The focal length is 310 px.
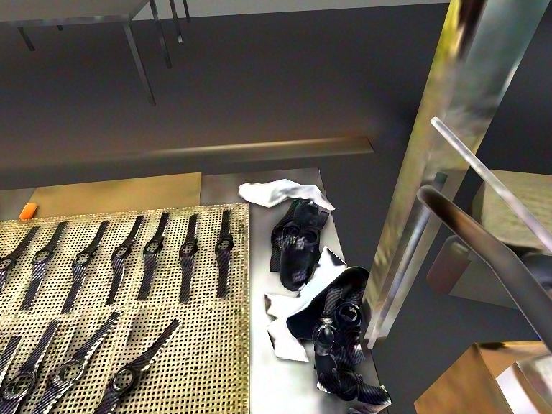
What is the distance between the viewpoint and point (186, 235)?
2.128 ft

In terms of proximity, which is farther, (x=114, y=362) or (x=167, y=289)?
(x=167, y=289)

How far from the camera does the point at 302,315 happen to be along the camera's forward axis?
1.642ft

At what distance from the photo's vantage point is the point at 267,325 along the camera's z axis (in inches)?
20.46

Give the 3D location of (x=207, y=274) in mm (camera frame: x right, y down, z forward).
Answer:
(-128, 125, 582)

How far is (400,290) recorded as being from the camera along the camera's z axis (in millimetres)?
365

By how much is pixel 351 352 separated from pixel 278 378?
11.8cm

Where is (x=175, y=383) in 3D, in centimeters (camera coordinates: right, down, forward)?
(-14.5, 25.5, 45.2)

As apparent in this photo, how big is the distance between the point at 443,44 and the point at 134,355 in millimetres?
543

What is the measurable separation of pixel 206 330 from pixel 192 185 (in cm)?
38.1

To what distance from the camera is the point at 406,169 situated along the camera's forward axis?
27.3 centimetres

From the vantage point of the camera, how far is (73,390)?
449 mm

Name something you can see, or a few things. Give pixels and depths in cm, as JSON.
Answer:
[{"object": "striped watch strap", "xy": [111, 390], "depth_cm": 43.5}, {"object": "cardboard sheet", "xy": [62, 196], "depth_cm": 76.3}]

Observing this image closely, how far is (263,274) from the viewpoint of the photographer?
59.1 centimetres

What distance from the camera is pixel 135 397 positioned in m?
0.440

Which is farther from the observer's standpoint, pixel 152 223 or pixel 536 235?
pixel 152 223

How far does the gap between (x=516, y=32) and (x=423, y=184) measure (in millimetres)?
111

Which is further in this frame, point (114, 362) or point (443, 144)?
point (114, 362)
